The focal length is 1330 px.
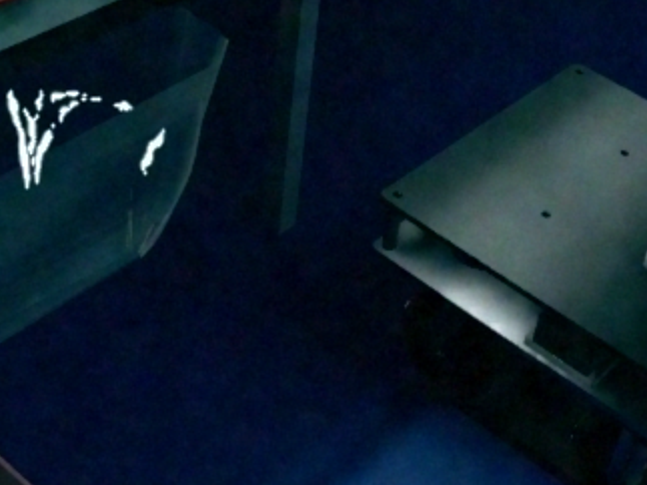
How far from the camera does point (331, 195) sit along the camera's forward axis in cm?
230.9

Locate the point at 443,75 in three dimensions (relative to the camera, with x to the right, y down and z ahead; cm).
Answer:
(23.9, -33.2, 261.5)

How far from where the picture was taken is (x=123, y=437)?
6.172 feet

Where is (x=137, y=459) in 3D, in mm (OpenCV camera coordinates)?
(-255, 297, 1855)

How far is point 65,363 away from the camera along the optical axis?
197.2 cm

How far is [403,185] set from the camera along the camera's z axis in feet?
5.69

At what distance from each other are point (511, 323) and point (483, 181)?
0.20 meters

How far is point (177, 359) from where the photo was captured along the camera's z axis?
78.62 inches

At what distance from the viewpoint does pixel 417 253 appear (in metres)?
1.77

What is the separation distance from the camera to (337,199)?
2.30 m

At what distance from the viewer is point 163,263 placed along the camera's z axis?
2145 mm

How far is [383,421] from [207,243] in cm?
45.3

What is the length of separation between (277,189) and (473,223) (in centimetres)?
54.6
